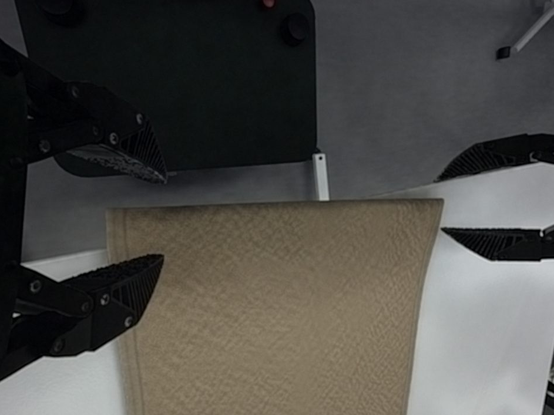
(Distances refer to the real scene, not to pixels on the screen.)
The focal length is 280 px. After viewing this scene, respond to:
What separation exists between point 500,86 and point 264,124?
1.548 metres

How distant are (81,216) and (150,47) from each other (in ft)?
1.897

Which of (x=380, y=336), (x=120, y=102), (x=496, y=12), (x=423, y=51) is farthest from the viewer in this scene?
(x=496, y=12)

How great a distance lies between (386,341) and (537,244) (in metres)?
0.192

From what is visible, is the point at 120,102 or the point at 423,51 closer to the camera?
the point at 120,102

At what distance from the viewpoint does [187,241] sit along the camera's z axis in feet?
0.717

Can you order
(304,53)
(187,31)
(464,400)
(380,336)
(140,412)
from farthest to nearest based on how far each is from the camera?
(304,53)
(187,31)
(464,400)
(380,336)
(140,412)

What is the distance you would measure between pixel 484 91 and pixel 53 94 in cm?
188.8

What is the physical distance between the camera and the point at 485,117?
1.507 meters

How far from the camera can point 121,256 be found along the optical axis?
20.3 centimetres

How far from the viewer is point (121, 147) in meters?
0.134

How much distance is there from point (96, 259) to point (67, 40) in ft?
1.786

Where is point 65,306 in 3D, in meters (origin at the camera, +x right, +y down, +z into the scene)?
(-0.075, 0.035, 0.099)

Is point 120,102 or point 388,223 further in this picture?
point 388,223

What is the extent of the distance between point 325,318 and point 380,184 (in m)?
1.135

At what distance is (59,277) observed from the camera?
20.4 centimetres

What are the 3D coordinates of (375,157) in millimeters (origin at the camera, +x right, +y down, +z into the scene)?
(453, -228, 1274)

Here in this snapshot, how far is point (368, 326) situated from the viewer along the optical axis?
32.4 cm

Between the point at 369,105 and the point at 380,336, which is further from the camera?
the point at 369,105

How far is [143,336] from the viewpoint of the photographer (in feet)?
0.739

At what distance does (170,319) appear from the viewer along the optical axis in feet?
0.761

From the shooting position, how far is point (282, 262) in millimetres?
258

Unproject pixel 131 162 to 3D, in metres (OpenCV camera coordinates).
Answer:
(-0.075, -0.023, 0.146)
